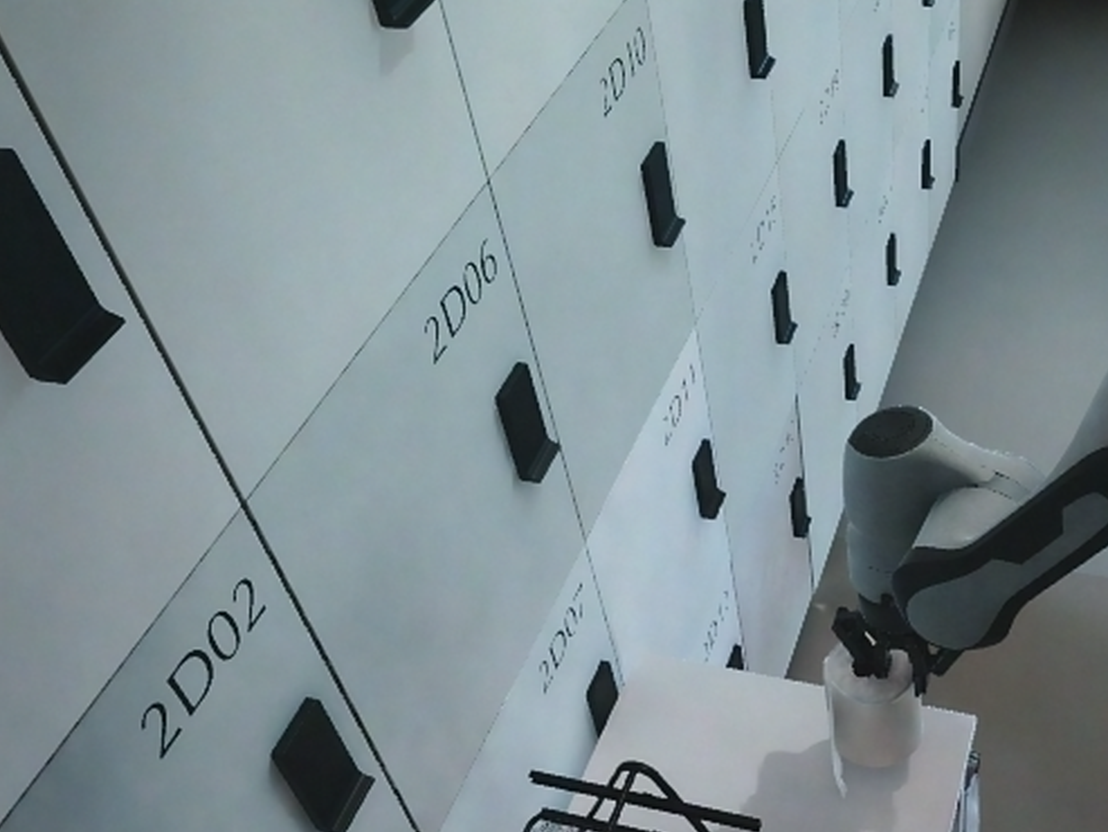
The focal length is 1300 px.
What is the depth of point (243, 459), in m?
0.822
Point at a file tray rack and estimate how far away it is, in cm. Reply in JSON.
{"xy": [673, 806], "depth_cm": 114.4}
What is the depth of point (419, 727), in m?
1.092
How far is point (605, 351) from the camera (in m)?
1.360
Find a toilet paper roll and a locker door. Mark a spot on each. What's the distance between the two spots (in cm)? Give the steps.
Toilet paper roll: at (877, 722), depth ≈ 129.2 cm
Locker door: at (610, 131), depth ≈ 128.9 cm
Difference across the image ≈ 64.6 cm
Depth difference = 129.2 − 128.9 = 0.3 cm
Distance = √(difference across the image² + depth difference²) = √(64.6² + 0.3²) = 64.6 cm
